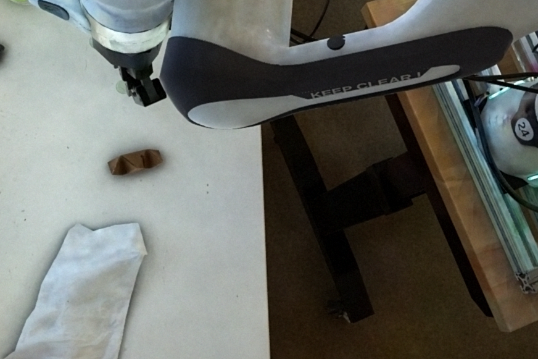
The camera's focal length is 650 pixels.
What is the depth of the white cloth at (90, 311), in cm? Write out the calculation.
Physical size ≈ 10.6 cm
Opposite edges: (40, 286), (123, 329)
Apparent size = √((123 − 40)² + (329 − 286)²) = 93 px
Distance = focal length × physical size ÷ apparent size = 650 × 10.6 ÷ 93 = 74.1 cm
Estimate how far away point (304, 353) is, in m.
1.903
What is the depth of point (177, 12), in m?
0.504
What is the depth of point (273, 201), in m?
1.976
